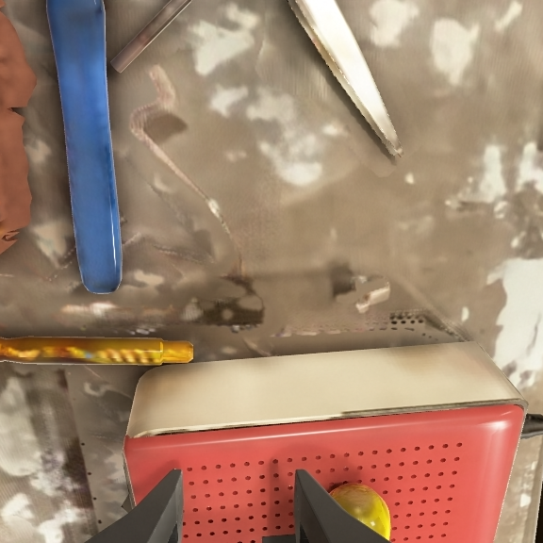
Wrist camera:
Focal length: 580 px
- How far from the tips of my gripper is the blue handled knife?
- Close to 0.114 m.
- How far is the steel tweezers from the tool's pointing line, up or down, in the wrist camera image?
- Jog 0.111 m up.
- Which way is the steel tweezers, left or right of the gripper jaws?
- Right, as far as I can tell.
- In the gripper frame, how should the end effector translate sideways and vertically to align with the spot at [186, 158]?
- You'd move 0.018 m left and 0.083 m up.
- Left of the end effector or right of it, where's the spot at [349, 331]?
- Right, that's it.
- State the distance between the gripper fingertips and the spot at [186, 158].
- 0.109 m in a straight line.
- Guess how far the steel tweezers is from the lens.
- It's roughly 0.183 m from the lens.
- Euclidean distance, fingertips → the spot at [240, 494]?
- My estimate: 0.060 m.
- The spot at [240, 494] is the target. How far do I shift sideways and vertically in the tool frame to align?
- It's 0.001 m right and 0.039 m down.
